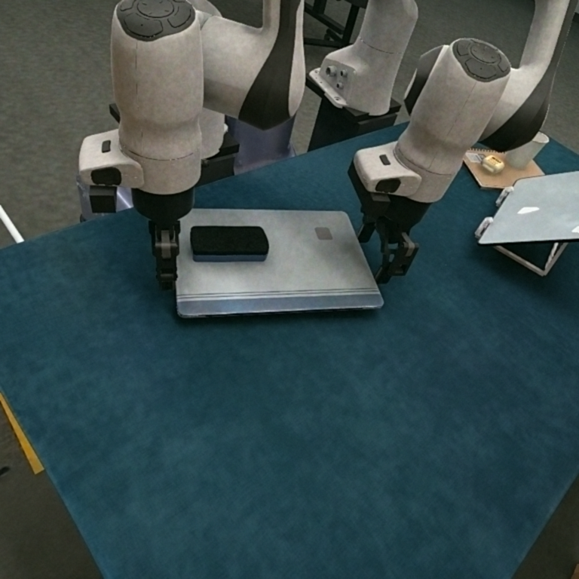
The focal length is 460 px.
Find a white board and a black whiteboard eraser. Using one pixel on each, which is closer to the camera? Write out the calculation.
White board: pixel (546, 209), depth ≈ 82.8 cm
Black whiteboard eraser: pixel (211, 237), depth ≈ 66.6 cm
Depths: 66.6 < 82.8
Closer to the camera: black whiteboard eraser
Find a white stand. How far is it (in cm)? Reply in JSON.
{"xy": [523, 262], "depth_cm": 86.6}
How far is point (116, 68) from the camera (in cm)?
42.1
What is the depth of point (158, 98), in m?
0.427
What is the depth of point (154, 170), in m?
0.486
